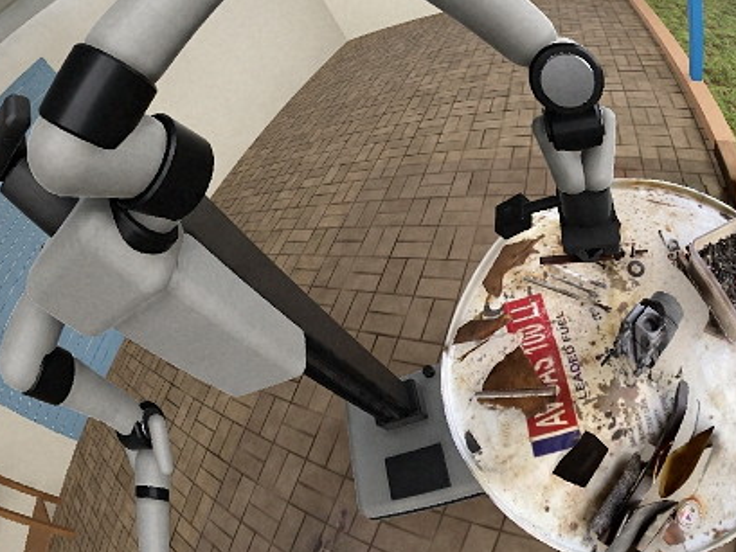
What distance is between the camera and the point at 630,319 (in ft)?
1.112

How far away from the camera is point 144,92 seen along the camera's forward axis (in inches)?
8.60

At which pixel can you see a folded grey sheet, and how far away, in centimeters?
(627, 540), 26.1 centimeters

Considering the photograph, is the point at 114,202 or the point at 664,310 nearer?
the point at 114,202

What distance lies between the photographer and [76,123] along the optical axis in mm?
184

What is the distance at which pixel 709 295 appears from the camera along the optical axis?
344 mm

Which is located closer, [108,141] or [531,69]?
[108,141]

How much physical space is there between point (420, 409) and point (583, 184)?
0.927 metres

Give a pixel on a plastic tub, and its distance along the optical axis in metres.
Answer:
[699,277], 0.362 metres

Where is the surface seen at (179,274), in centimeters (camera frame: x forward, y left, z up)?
(38.3, 21.6, 0.3)

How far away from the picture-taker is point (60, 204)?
29.9 cm

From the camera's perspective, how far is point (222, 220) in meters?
0.567

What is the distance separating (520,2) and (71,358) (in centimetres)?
66.8

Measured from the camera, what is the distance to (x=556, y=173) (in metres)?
0.316

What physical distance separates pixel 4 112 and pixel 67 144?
0.138 m

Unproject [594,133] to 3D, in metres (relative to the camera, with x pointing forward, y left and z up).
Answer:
(0.272, -0.204, 0.131)

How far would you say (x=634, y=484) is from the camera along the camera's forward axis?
286 millimetres

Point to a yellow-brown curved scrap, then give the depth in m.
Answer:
[682,468], 0.262 m

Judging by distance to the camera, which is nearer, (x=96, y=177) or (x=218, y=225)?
(x=96, y=177)

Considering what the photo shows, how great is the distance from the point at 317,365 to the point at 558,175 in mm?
615
